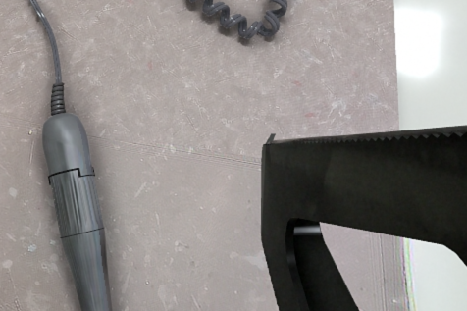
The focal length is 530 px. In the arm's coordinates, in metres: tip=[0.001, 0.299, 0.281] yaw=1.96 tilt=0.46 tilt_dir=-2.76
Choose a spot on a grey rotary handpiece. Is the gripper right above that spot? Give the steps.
Grey rotary handpiece: at (82, 209)
Spot straight below the gripper: (147, 203)
Error right in the image ≈ -0.040 m
Error up in the image ≈ -0.004 m
Image right, in the arm's axes = (cos(yaw), sin(yaw)) = (cos(1.96), sin(1.96)) = (-0.379, 0.925)
Image up, in the arm's axes = (-sin(yaw), cos(yaw)) = (-0.925, -0.379)
Move = error right × image right + error up × image up = -0.040 × (-0.379, 0.925) + (-0.004) × (-0.925, -0.379) = (0.019, -0.035) m
New position = tip + move = (0.001, 0.299) + (0.019, -0.035) = (0.020, 0.264) m
Length of the move = √(0.019² + (-0.035)²) = 0.040 m
Lined up (within 0.02 m)? 0.040 ≥ 0.02, so no
